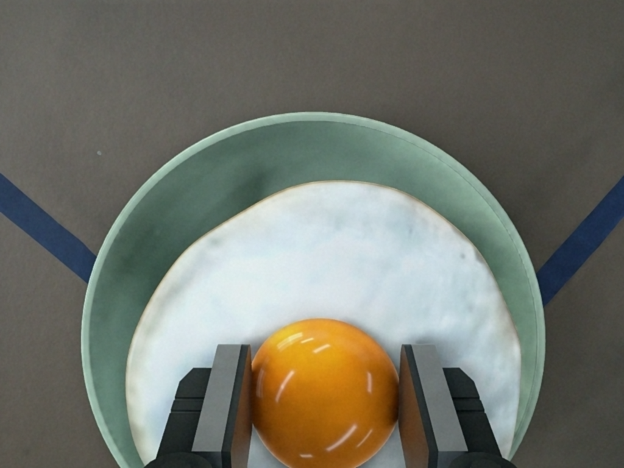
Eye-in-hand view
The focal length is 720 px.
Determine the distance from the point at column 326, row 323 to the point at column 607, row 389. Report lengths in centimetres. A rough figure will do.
13 cm.
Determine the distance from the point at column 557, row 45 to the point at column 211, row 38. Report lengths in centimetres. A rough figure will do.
11 cm.
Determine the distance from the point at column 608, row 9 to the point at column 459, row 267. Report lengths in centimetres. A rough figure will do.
13 cm.
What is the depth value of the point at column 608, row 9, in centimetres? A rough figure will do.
23 cm.
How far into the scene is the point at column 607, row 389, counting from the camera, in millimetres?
245 mm.
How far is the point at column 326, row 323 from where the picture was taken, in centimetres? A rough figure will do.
16 cm.
